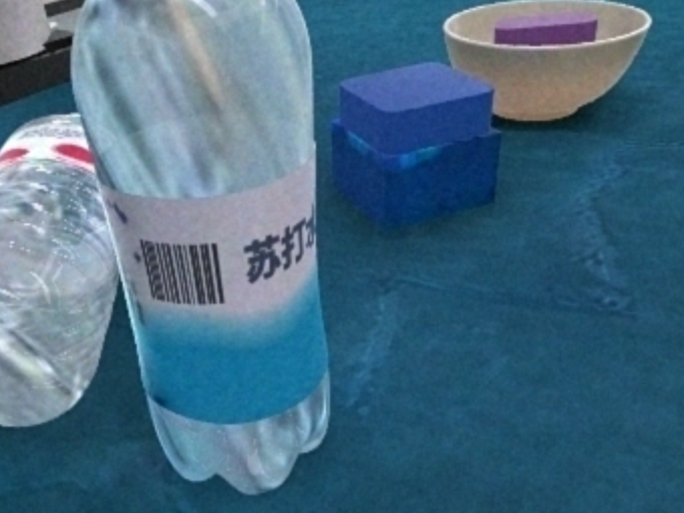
**How far back from the lens is the spot at pixel <190, 214>?**
17 cm

**Looking at this photo, is the spot at pixel <353, 147> or the small clear water bottle @ <194, 266> farther from where the picture was taken?**
The spot at pixel <353, 147>

**Would you say the blue block @ <437, 131> or the spot at pixel <560, 63> is farther from the camera?**
The spot at pixel <560, 63>

